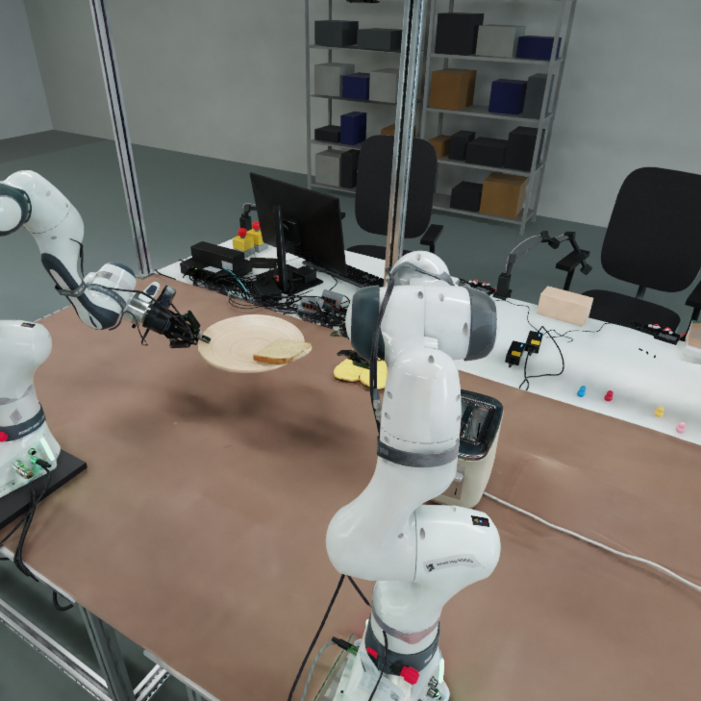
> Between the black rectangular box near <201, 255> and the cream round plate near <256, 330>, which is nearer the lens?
The cream round plate
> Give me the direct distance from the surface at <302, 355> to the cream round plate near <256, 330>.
0.25 m
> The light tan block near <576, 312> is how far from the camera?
2.19 m
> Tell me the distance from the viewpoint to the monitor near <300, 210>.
2.27 m
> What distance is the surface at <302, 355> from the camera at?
1.57 m
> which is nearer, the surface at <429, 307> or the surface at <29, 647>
The surface at <429, 307>
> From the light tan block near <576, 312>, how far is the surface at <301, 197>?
1.13 m
